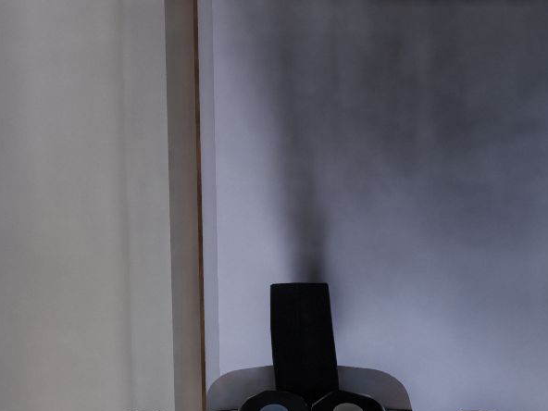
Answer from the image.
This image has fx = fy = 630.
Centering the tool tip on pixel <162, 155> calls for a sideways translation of 3.9 cm to the left.
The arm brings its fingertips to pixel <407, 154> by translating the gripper 2.3 cm to the right, 3.6 cm up and 1.0 cm forward.
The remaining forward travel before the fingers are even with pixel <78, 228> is 5.8 cm.
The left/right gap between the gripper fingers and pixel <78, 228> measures 6.8 cm to the left.
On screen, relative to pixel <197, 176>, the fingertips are lower.
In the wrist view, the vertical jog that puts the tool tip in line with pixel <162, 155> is 2.0 cm up.
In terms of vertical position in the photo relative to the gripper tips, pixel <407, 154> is further up.
